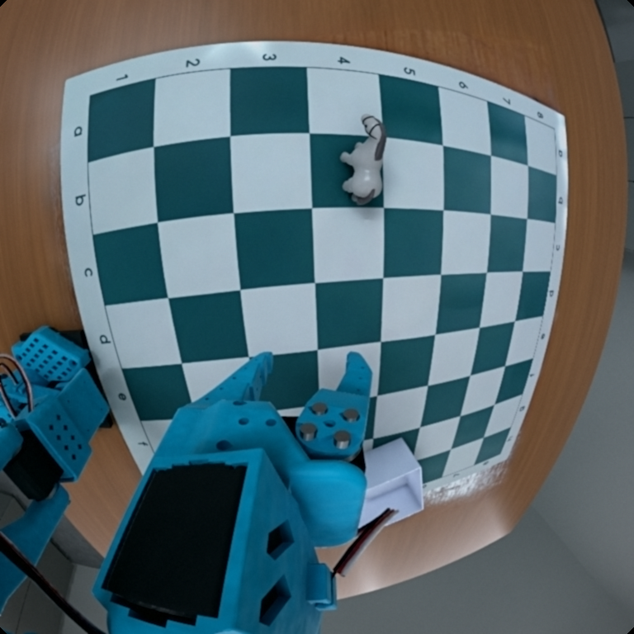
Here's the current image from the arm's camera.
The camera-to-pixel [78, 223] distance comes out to 177 mm.
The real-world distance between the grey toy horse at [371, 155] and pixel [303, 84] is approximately 85 mm.
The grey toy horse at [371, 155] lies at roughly 168 mm from the camera.
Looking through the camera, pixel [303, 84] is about 180 mm away.
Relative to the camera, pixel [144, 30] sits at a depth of 136 mm.
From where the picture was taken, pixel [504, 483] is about 436 mm away.
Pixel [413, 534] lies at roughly 421 mm from the camera.
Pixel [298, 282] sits 231 mm from the camera.
